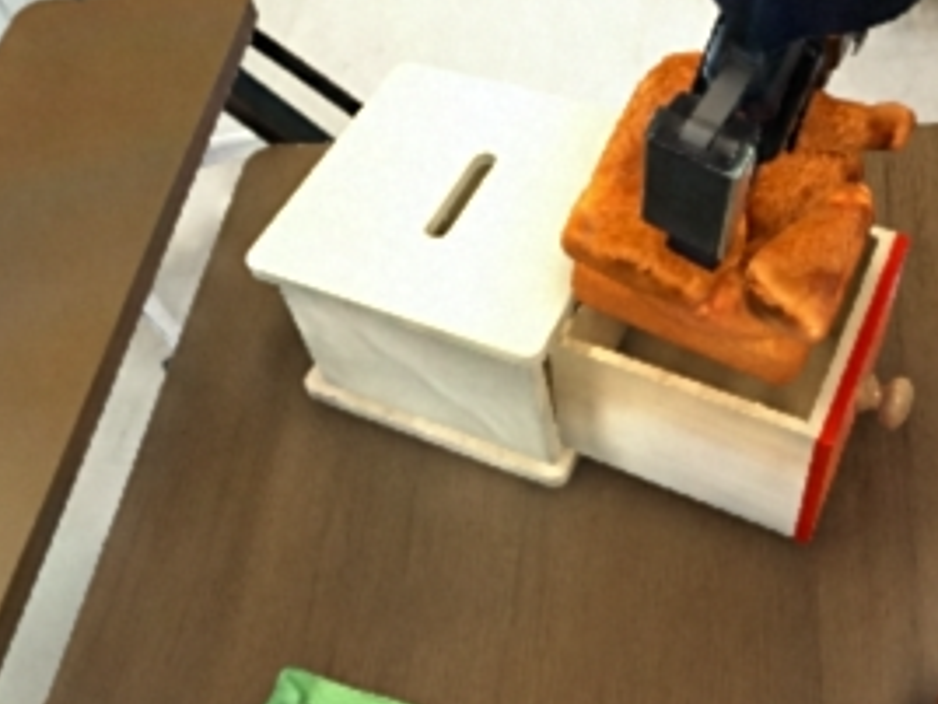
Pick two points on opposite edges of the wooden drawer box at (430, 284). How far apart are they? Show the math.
Physical span ≈ 18.1 cm
Opposite edges: (398, 430), (476, 77)
Span in pixels = √((476 - 398)² + (430 - 77)²) = 362 px
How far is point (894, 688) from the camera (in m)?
0.47
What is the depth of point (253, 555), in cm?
56.7
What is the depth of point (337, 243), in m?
0.54
